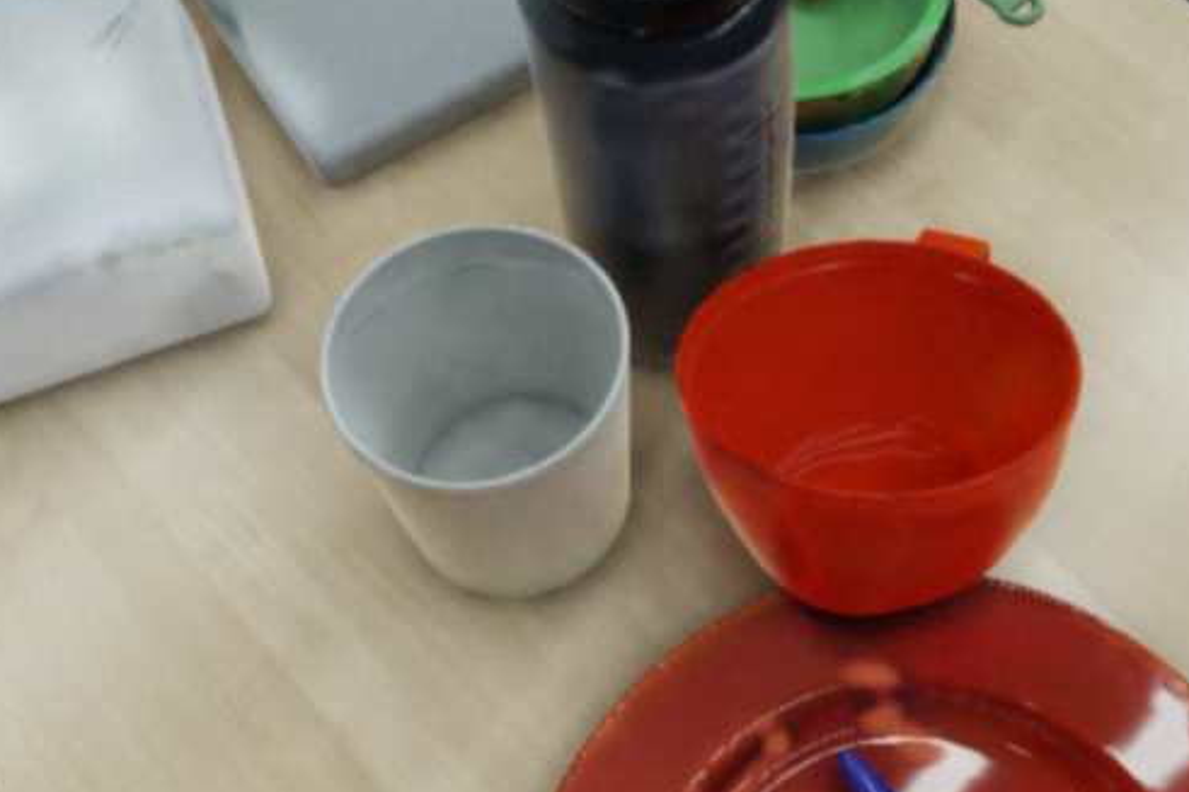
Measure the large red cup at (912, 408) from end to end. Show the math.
Physical size ~ 13.6 cm
Endpoints: (704, 478), (1079, 353)
Apparent size = sqrt((1079 - 704)**2 + (478 - 353)**2) = 395 px
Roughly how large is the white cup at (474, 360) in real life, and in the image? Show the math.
Physical size ~ 13.6 cm
Endpoints: (474, 222), (474, 590)
Apparent size = 590 - 222 = 368 px
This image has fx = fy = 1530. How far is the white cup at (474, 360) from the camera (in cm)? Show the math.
Distance = focal length * physical size / apparent size = 1530 * 13.6 / 368 = 56.5 cm
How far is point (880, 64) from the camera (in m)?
0.619
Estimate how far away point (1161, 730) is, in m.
0.530
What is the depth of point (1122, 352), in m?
0.629
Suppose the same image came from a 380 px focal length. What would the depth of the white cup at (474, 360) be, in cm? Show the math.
Distance = focal length * physical size / apparent size = 380 * 13.6 / 368 = 14.0 cm
